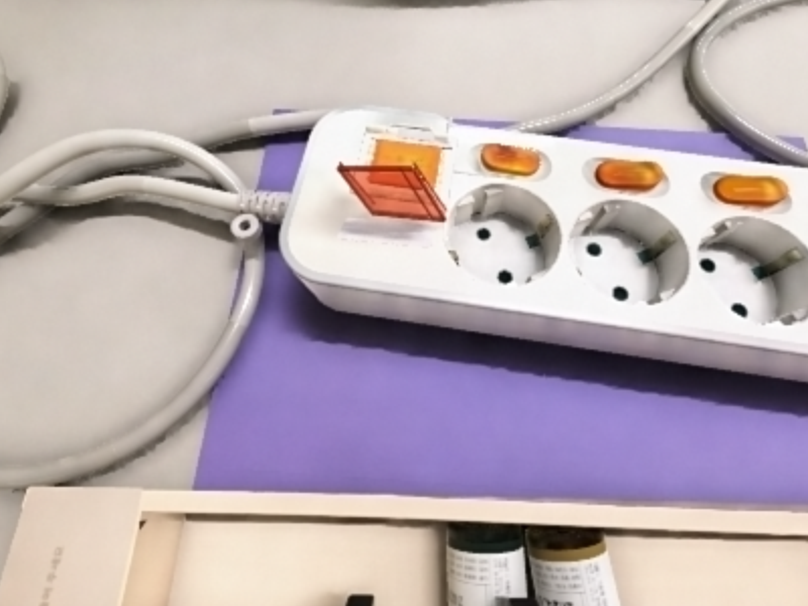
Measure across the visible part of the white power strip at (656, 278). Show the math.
Physical size: about 7.8 cm
Edge pixels: (645, 357), (674, 151)
Size in pixels = sqrt((674 - 645)^2 + (357 - 151)^2) = 208 px
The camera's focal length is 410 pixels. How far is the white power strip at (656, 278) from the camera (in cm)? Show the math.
Distance from the camera = focal length * physical size / size in pixels = 410 * 7.8 / 208 = 15.4 cm
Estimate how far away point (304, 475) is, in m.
0.150
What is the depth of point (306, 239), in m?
0.137
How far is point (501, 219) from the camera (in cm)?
16.0
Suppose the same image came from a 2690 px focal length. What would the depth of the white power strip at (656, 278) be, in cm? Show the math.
Distance from the camera = focal length * physical size / size in pixels = 2690 * 7.8 / 208 = 100.9 cm
